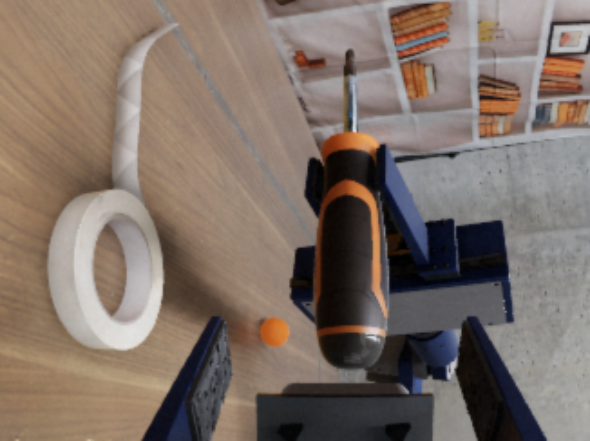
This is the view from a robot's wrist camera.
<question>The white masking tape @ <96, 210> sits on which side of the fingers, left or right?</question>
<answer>left</answer>
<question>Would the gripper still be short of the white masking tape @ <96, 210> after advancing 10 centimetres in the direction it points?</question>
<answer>Yes</answer>
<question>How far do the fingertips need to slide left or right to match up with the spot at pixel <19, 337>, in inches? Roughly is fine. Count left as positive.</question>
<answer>+8</answer>
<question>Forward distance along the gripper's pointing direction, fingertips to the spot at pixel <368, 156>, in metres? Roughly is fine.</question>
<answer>0.10</answer>
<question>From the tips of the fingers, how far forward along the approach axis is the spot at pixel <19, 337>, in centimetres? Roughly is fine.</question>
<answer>6</answer>
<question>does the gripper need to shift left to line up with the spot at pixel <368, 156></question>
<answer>No</answer>
